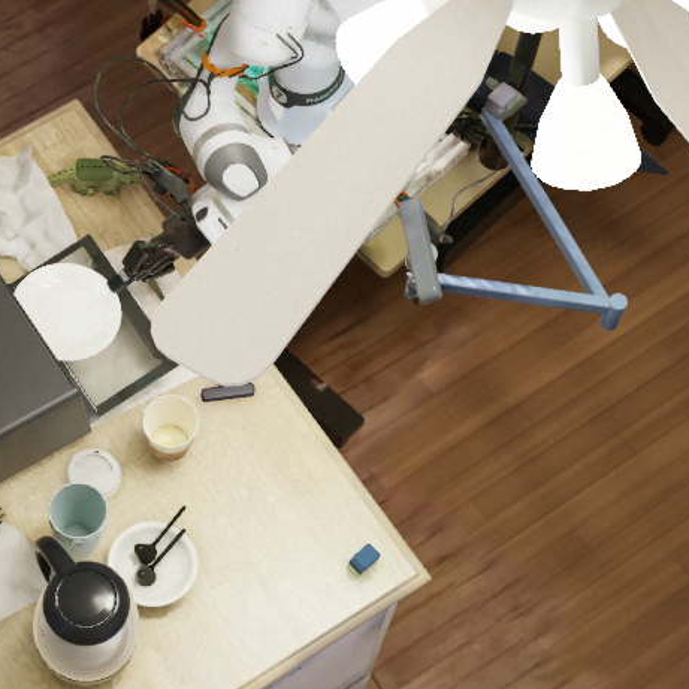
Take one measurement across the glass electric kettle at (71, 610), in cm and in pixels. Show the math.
Real span: about 14.8 cm
Edges: (35, 610), (137, 610)
Span in the image = 137 - 35 = 102 px
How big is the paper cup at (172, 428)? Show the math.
Real span: about 9.1 cm
Edges: (142, 413), (194, 439)
Span in the image = sqrt((194 - 142)^2 + (439 - 413)^2) = 58 px
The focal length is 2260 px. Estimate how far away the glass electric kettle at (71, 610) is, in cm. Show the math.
Distance = focal length * real span / span in the image = 2260 * 14.8 / 102 = 327.9 cm
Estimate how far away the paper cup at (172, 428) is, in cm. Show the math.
Distance = focal length * real span / span in the image = 2260 * 9.1 / 58 = 354.6 cm
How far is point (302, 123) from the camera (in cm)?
378.6
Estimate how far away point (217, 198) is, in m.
3.459
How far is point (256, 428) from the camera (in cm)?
362.2
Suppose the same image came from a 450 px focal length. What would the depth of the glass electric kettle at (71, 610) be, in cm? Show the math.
Distance = focal length * real span / span in the image = 450 * 14.8 / 102 = 65.3 cm
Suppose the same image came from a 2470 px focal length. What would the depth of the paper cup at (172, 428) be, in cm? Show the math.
Distance = focal length * real span / span in the image = 2470 * 9.1 / 58 = 387.5 cm
